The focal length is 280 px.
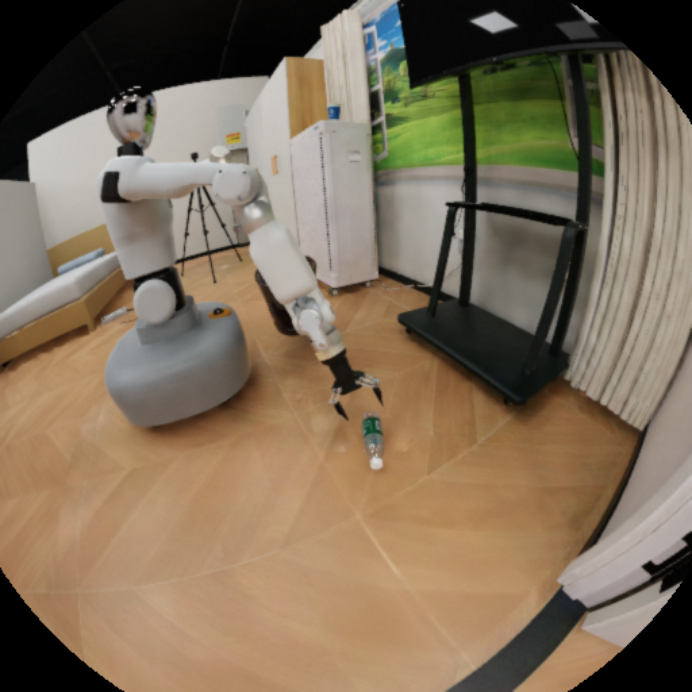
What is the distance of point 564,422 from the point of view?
28.20 inches

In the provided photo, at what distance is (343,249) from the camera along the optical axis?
5.251 feet

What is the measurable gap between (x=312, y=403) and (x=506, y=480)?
0.637m

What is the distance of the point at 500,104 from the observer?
30.05 inches

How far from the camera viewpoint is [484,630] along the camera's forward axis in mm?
294

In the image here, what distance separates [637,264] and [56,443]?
7.235ft

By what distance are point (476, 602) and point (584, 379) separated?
836 millimetres

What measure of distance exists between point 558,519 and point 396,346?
0.895 meters

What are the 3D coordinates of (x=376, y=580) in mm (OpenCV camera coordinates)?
(61, 474, 433)

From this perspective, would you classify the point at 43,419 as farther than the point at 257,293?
No

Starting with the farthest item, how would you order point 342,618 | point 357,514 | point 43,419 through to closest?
point 43,419 > point 357,514 > point 342,618

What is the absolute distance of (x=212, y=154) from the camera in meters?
0.900

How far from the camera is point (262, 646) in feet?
0.985

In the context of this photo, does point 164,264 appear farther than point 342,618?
Yes

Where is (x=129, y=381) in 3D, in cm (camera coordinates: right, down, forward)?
(-64.4, 10.6, 66.5)

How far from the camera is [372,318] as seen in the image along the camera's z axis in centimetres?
143.6

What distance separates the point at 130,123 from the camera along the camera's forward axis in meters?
0.478
